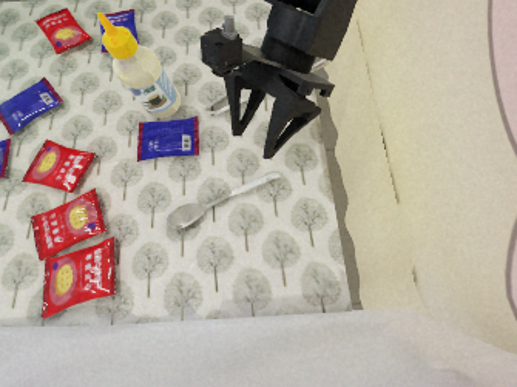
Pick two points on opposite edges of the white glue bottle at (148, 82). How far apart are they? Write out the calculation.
True size ≈ 5.7 cm
Opposite edges: (132, 93), (166, 72)
Size in pixels = √((166 − 132)² + (93 − 72)²) = 40 px
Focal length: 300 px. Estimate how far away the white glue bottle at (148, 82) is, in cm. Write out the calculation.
Depth = focal length × true size ÷ size in pixels = 300 × 5.7 ÷ 40 = 42.8 cm
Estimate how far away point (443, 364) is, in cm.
21.9
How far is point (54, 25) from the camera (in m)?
0.568
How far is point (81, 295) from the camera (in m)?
0.393
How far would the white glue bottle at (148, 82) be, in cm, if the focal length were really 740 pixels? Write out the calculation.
Depth = focal length × true size ÷ size in pixels = 740 × 5.7 ÷ 40 = 105.5 cm
